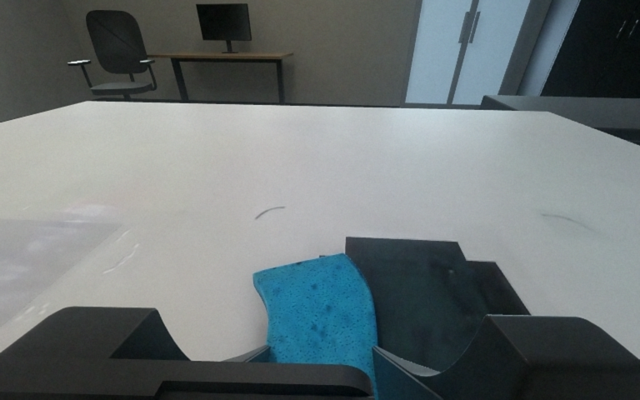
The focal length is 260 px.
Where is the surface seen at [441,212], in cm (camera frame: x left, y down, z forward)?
(-13.4, 1.3, 28.6)

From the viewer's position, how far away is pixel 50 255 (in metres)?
0.228

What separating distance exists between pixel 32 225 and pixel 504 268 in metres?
0.449

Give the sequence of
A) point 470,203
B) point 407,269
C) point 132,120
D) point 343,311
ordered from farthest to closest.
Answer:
point 132,120, point 470,203, point 407,269, point 343,311

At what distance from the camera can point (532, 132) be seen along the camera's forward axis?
0.523m

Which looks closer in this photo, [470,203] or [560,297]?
[560,297]

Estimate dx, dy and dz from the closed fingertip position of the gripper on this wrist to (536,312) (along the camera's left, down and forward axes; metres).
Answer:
(-0.152, -0.006, 0.037)

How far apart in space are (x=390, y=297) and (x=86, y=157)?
1.622ft

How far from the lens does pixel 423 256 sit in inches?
8.98

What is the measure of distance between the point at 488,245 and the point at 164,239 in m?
0.304

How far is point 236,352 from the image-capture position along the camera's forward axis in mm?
158

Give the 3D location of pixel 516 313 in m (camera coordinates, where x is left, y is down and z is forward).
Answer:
(-0.137, 0.079, 0.181)

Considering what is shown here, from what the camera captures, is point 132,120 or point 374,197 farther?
point 132,120

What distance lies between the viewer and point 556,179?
0.352m

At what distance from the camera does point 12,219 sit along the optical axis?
0.272 metres

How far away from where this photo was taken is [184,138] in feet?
1.600

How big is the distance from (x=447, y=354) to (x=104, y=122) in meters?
0.742

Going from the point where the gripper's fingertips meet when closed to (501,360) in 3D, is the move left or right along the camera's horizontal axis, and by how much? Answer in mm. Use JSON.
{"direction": "right", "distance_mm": 31}

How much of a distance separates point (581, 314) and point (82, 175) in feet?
1.811

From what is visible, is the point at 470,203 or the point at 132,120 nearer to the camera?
the point at 470,203

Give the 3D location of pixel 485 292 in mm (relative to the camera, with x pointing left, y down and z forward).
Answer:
(-125, 70, 196)

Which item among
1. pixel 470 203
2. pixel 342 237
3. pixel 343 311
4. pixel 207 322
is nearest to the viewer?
pixel 343 311

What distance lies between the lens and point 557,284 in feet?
0.665

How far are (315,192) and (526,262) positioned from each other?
0.710 feet

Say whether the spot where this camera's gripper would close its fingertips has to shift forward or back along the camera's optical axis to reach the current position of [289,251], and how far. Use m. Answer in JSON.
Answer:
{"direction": "forward", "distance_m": 0.088}

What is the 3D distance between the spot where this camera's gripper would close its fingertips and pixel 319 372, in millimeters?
125

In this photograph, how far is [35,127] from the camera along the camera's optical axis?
0.547 metres
